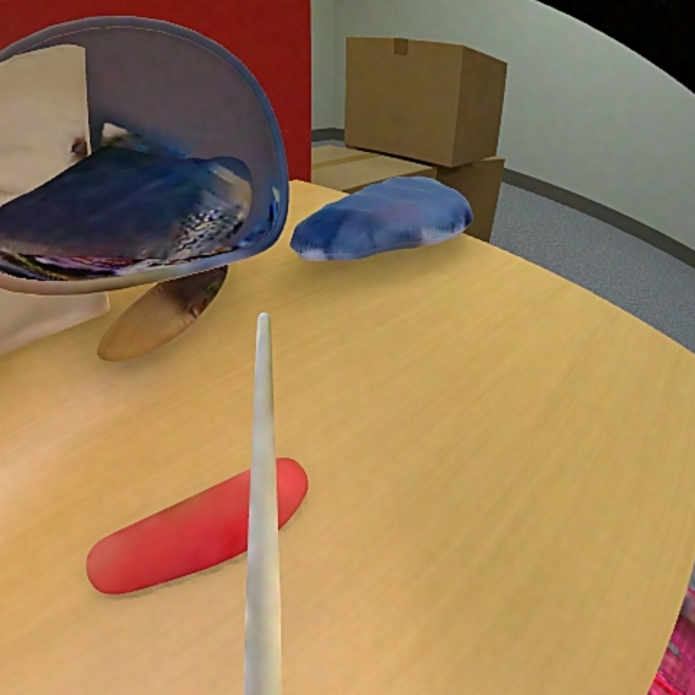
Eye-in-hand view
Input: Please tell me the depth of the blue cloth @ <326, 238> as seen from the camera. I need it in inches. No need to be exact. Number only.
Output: 13
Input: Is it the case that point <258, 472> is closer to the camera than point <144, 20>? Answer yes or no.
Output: Yes
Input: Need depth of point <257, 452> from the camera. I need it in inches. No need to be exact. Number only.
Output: 4
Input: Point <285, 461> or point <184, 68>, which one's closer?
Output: point <285, 461>
